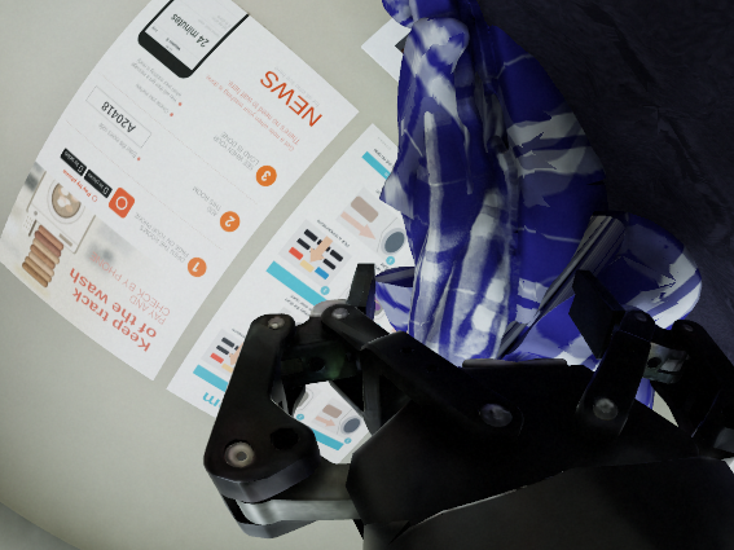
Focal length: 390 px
The surface at x=399, y=89 lies at roughly 16.5 centimeters from the camera.
From the surface at x=466, y=199 to the surface at x=445, y=88 it is 4.7 centimeters.
When the surface at x=249, y=387 and the surface at x=466, y=199 are compared by camera distance, the farther is the surface at x=466, y=199.
Subtracting the depth of the surface at x=445, y=88 from that of the surface at x=264, y=23 gives 38.4 centimeters.
Of the surface at x=198, y=496 and the surface at x=659, y=469, the camera is closer to the surface at x=659, y=469.
